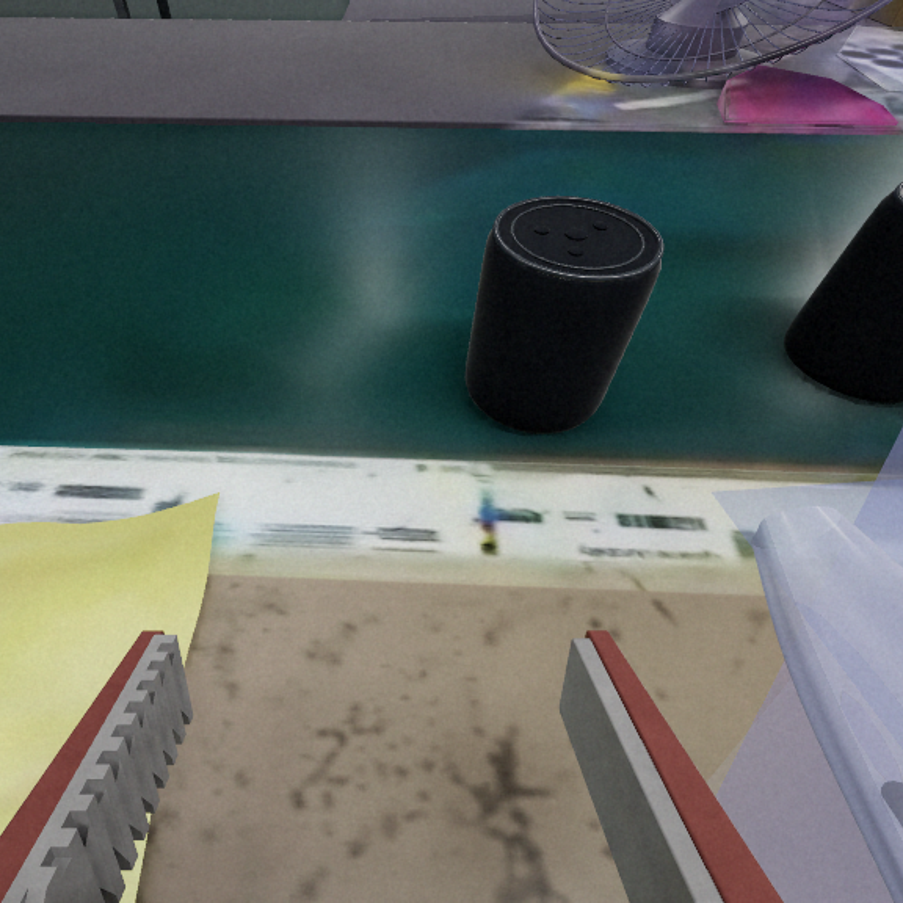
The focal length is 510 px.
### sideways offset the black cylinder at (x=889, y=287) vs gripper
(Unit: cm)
22.8 centimeters right

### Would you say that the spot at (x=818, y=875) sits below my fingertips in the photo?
yes

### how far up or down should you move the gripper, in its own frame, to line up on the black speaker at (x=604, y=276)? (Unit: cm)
6.1 centimeters up

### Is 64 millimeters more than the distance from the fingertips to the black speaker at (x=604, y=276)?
no

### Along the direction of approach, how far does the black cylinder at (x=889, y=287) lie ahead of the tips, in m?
0.168 meters

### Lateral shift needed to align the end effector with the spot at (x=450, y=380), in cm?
3.7 centimeters right

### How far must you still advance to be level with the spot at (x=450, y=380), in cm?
19.6 centimeters

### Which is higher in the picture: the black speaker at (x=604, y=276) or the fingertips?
the black speaker at (x=604, y=276)

